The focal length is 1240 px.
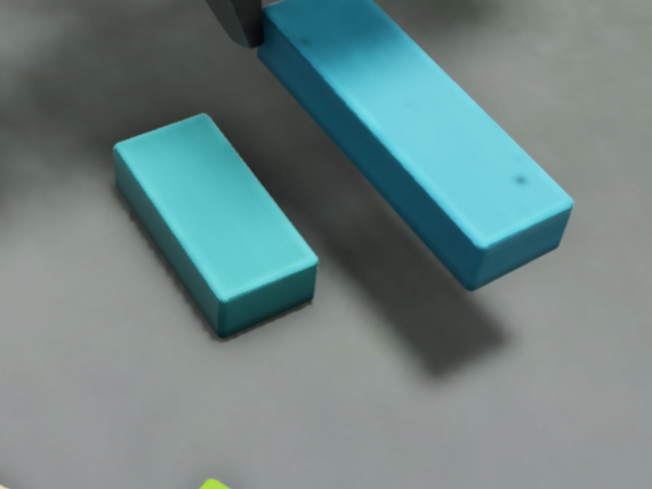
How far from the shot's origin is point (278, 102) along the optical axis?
0.342m

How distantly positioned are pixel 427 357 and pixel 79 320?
0.082m

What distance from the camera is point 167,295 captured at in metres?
0.296

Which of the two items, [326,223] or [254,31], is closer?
[254,31]

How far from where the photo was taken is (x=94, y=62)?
1.135 ft

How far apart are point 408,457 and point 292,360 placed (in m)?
0.036

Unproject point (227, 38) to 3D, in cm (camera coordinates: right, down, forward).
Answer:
(-2.8, -5.9, 35.8)

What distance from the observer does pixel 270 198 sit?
29.8 centimetres

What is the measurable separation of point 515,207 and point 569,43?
132 mm

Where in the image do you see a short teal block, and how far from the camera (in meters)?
(235, 225), 0.291 meters

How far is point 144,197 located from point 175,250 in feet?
0.053

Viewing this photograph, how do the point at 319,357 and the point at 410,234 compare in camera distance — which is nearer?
the point at 319,357

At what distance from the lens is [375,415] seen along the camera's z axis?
0.916 feet

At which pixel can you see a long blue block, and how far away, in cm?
(469, 222), 25.1 cm

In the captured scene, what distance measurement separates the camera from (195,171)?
0.987 feet

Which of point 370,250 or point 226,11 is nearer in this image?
point 226,11

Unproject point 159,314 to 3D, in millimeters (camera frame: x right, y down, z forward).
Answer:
(-39, 16, 292)

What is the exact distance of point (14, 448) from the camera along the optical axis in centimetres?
26.6

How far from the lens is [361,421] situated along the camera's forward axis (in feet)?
0.911
